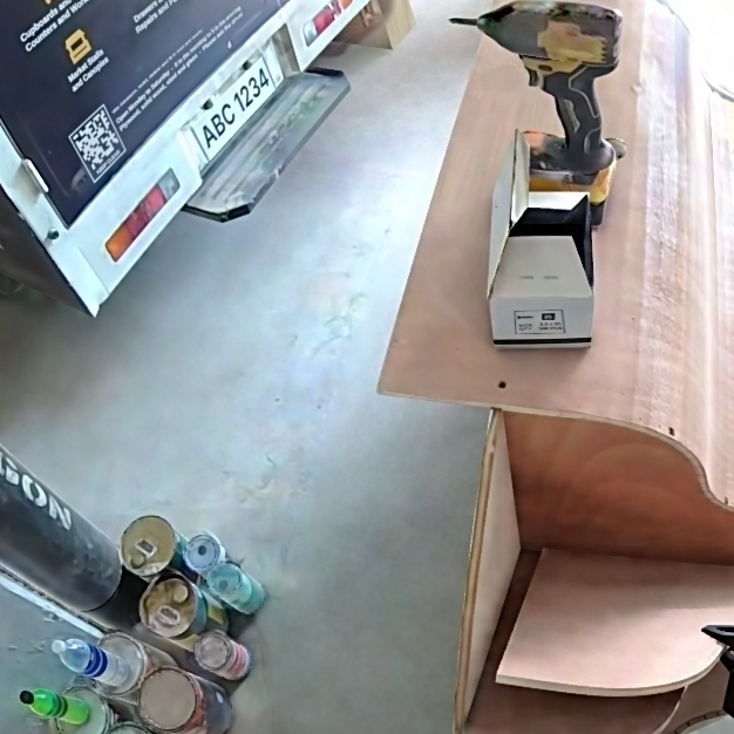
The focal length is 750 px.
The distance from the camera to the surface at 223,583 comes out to 178 cm.
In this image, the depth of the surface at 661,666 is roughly 60 cm.
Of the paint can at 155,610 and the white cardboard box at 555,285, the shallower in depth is the white cardboard box.
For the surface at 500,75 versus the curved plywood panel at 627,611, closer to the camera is the curved plywood panel at 627,611.
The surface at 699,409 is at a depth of 69 cm.
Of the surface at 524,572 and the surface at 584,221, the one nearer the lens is the surface at 584,221.
